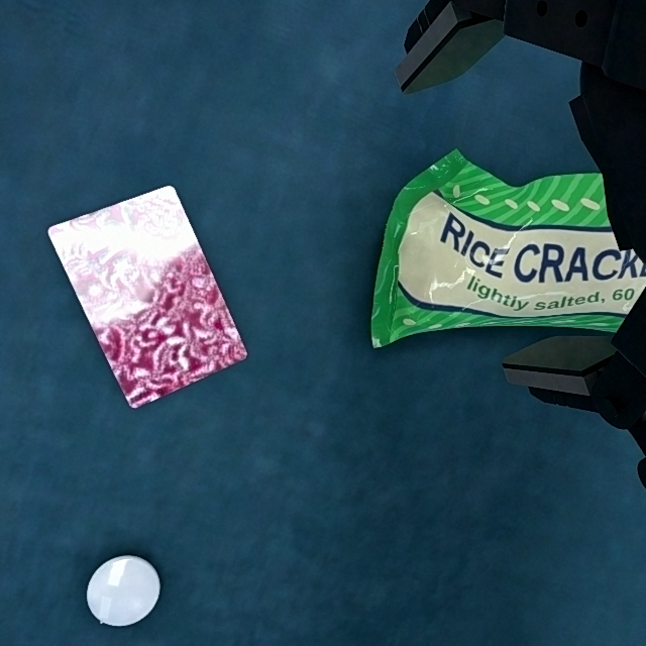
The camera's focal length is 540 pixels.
the white disc at pixel x=130, y=581 camera range:
8.8 inches.
range to the pink marbled card at pixel x=150, y=337:
9.2 inches.
3D dist the surface at x=636, y=7 to the pink marbled card at pixel x=150, y=337:
8.0 inches.
the surface at x=85, y=262 range from camera:
9.0 inches.
